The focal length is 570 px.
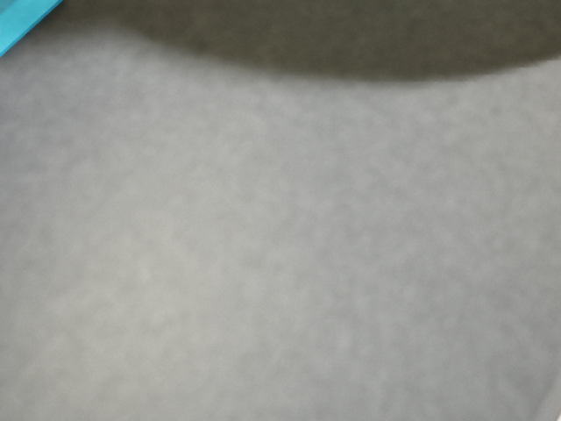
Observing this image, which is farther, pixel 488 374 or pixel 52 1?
pixel 52 1

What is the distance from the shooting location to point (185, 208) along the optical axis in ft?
0.382

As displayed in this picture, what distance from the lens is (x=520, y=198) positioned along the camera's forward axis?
116mm

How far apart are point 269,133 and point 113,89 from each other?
0.036 metres

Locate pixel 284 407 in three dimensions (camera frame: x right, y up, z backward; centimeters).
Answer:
(0.1, -3.6, -10.5)

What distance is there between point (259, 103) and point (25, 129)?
0.166 ft

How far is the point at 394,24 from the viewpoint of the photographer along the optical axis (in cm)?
12.9

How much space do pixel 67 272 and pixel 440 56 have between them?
91 millimetres

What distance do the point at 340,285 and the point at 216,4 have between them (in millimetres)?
70

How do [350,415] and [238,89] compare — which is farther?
[238,89]

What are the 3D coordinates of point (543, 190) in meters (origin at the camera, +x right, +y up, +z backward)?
(0.054, 0.004, -0.117)

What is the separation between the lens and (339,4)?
13.1cm

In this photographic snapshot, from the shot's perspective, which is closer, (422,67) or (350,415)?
(350,415)

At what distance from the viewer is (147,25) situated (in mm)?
130

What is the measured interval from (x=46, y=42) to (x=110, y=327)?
0.218 ft

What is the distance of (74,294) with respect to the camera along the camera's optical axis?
0.111 meters

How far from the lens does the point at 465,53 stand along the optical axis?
0.415 feet

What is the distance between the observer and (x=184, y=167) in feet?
0.391

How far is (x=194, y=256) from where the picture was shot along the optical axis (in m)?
0.113

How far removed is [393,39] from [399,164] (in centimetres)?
3.0

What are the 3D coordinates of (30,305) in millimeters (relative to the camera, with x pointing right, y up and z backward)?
(-49, -19, -111)
